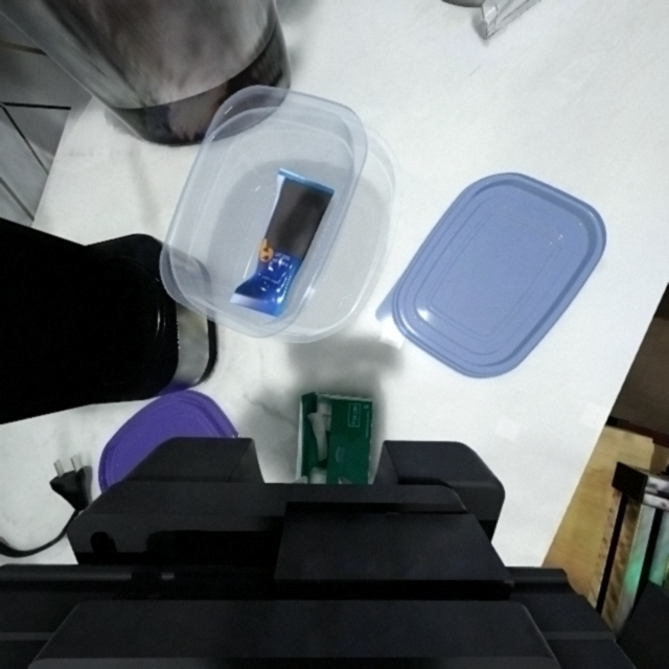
<question>I want to touch the black power cord at (74, 491). How should I move, in my own frame (centimeters)? Return JSON. Use signs: + is right and down and forward.</question>
<answer>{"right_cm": -27.0, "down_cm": 9.2, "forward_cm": 7.0}</answer>
<question>How far forward, along the gripper's axis, is the snack bar at (305, 200) from the tips of the jaws (centimeters)? Return JSON.</question>
<answer>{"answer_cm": 9.9}</answer>
<question>How far is it from the fingertips to the spot at (366, 393) (centimeters)? Return JSON.</question>
<answer>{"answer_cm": 7.6}</answer>
<question>sideways and vertical correction to aim the gripper at the spot at (172, 113) (centimeters)? Return JSON. Use signs: + is right and down.</question>
<answer>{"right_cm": -14.2, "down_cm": -27.8}</answer>
<question>Aligning with the snack bar at (305, 200). Lateral correction? Vertical correction (centimeters)? Return JSON. Use signs: + is right and down.</question>
<answer>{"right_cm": -1.6, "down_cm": -19.4}</answer>
